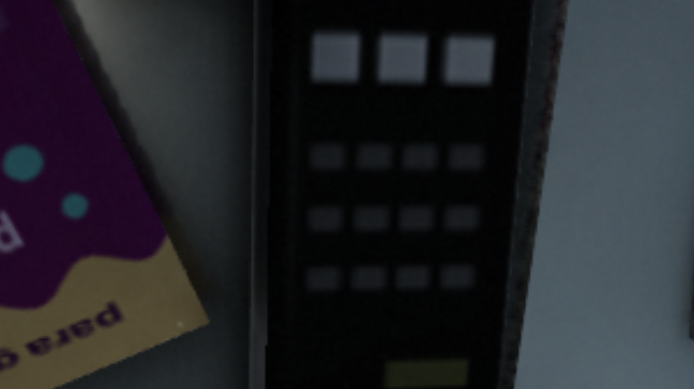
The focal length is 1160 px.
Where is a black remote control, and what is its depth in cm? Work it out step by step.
Pixel: (386, 256)
Opposite edges: (253, 79), (527, 83)
Apparent span = sqrt((527 - 253)**2 + (83 - 79)**2) = 274 px
True span ~ 4.4 cm
Distance from the camera = focal length * true span / apparent span = 1160 * 4.4 / 274 = 18.6 cm
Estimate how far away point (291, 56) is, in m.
0.179
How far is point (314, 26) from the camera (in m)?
0.178
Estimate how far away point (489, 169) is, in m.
0.193
